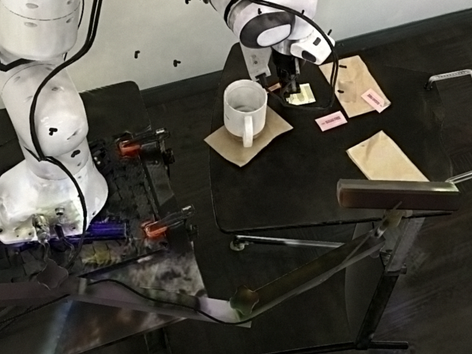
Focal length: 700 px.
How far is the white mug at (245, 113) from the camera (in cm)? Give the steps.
Actual size ≈ 14.2 cm
Edge pixels: (245, 79), (245, 146)
Apparent size = 146 - 79 = 67 px
Depth = focal length × actual size / apparent size = 700 × 14.2 / 67 = 148.4 cm
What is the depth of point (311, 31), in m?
1.395
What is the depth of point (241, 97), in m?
1.492
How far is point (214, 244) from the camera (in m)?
2.422
